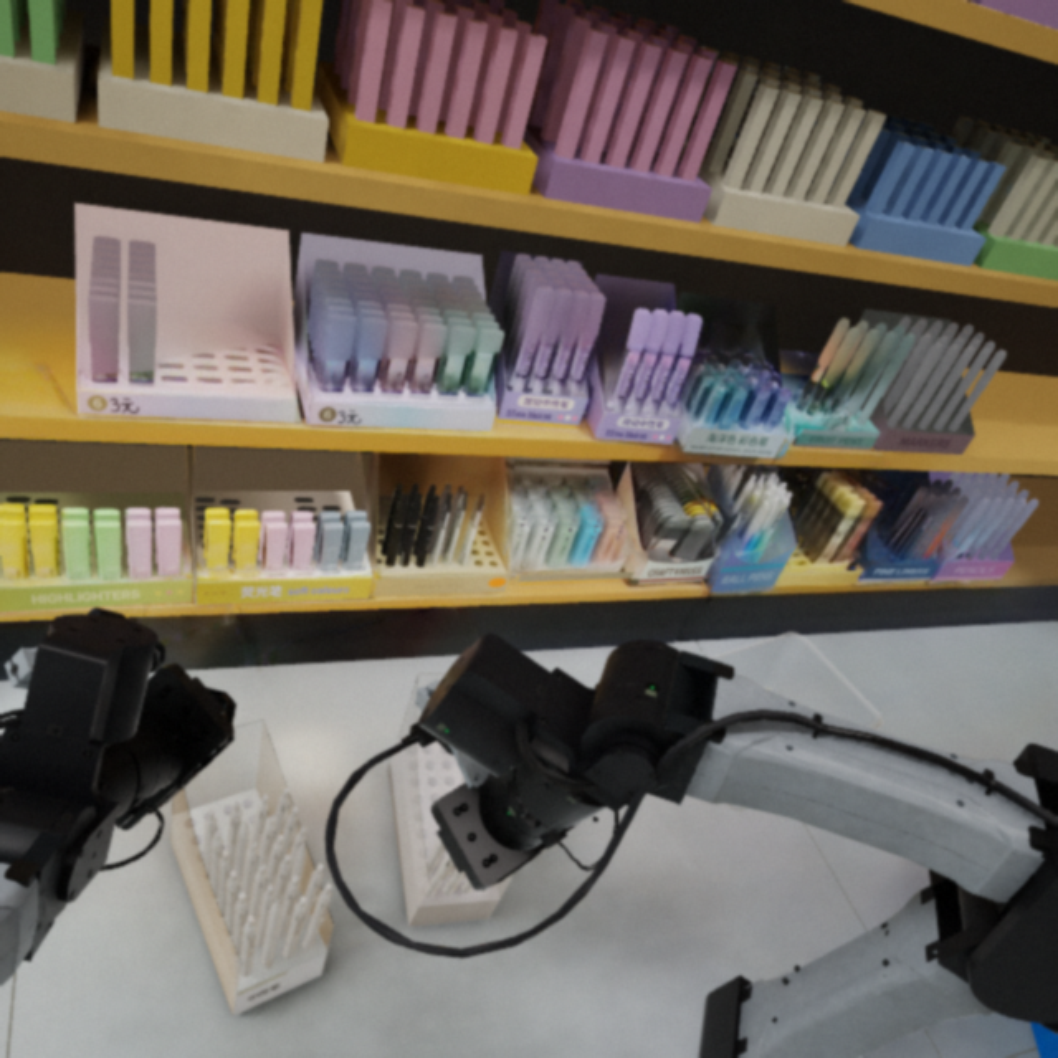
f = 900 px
For a 29 cm opening, is the pink display box located at 182,331 narrow enough?
A) No
B) Yes
=> B)
What's the distance to the mint display box located at 820,422 from the camera position?
A) 48.8 cm
B) 104.6 cm
=> B)
Checking: how far is the pink display box located at 182,331 from the mint display box located at 820,422?
A) 19.5 cm
B) 69.4 cm
C) 36.8 cm
=> B)
Give me the depth of the pink display box located at 182,331.
A) 84.2 cm
B) 183.2 cm
C) 866.8 cm
D) 398.5 cm
=> A)
